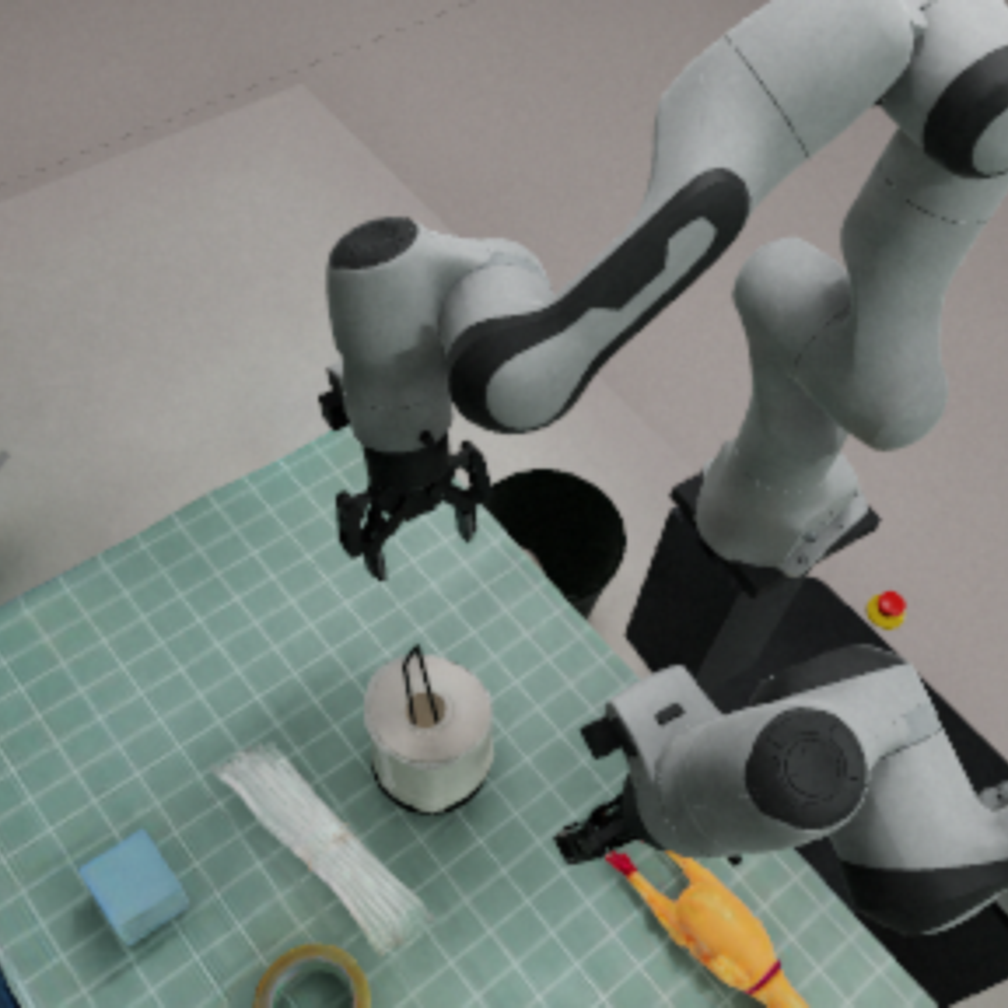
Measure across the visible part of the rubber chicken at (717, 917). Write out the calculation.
Physical size ≈ 7.0 cm
Edges: (689, 950), (737, 896)
Size in pixels = √((737 − 689)² + (950 − 896)²) = 72 px
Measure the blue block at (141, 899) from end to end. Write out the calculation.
Physical size ≈ 9.0 cm
Edges: (110, 850), (159, 926)
Size in pixels = √((159 − 110)² + (926 − 850)²) = 90 px
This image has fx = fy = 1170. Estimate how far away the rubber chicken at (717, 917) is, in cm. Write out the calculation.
Depth = focal length × physical size / size in pixels = 1170 × 7.0 / 72 = 113.8 cm
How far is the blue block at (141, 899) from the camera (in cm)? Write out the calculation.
Depth = focal length × physical size / size in pixels = 1170 × 9.0 / 90 = 117.0 cm
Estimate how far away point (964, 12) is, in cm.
83.9
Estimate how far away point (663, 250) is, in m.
0.820
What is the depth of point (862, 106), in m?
0.838
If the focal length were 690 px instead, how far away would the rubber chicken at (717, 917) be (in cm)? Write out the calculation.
Depth = focal length × physical size / size in pixels = 690 × 7.0 / 72 = 67.1 cm
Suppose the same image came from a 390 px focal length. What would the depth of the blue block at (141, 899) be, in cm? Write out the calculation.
Depth = focal length × physical size / size in pixels = 390 × 9.0 / 90 = 39.0 cm
